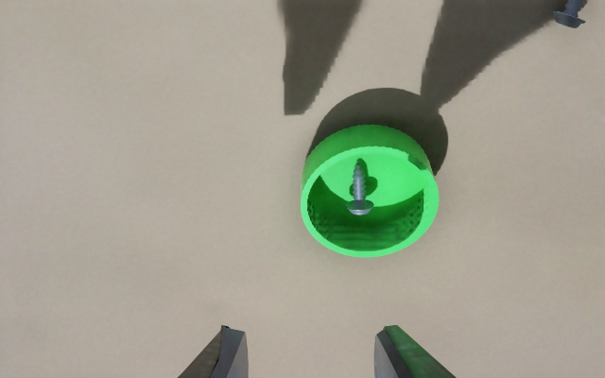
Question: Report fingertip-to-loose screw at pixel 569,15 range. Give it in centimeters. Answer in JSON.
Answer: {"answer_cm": 8.4}

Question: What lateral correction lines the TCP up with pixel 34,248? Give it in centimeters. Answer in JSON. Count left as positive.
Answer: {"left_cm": 7.3}

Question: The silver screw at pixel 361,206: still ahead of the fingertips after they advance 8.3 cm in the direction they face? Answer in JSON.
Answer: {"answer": false}

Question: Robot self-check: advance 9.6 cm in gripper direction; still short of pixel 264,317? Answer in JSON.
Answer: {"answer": false}

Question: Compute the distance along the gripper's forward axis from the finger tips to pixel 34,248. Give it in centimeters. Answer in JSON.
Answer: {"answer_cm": 4.6}

